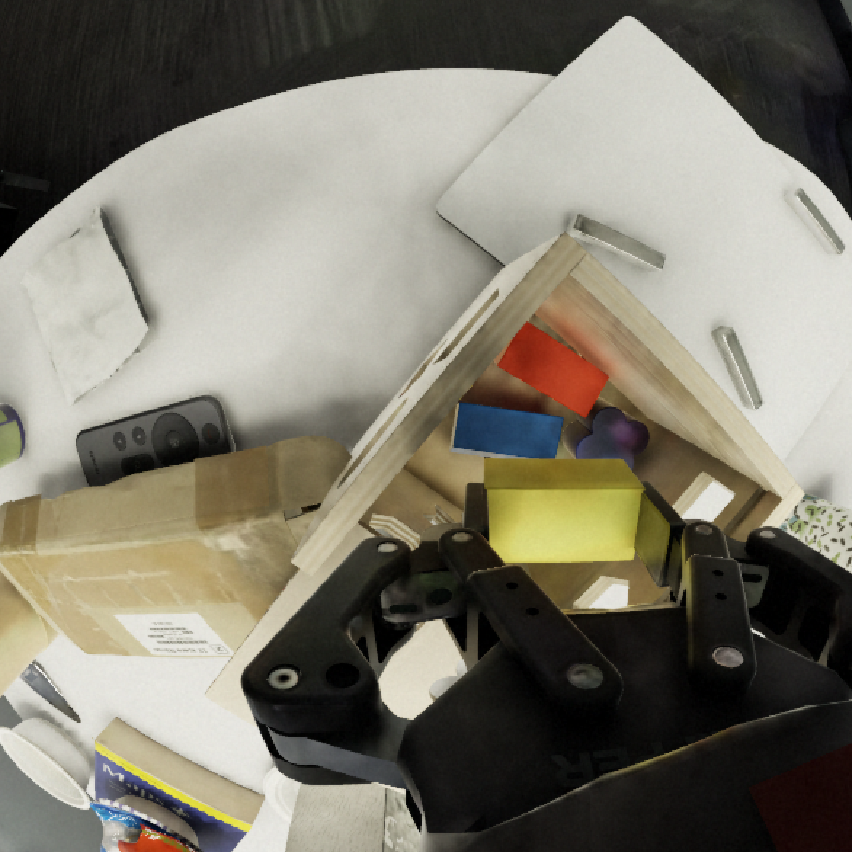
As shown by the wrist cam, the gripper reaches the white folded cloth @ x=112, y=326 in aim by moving up.
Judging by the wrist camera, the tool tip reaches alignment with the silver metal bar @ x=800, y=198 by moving up.
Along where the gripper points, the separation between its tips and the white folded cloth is ninety-seven millimetres.
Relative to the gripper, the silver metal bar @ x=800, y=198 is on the right.
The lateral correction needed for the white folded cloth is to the left.
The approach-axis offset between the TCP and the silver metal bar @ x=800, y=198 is one hundred twenty-one millimetres.
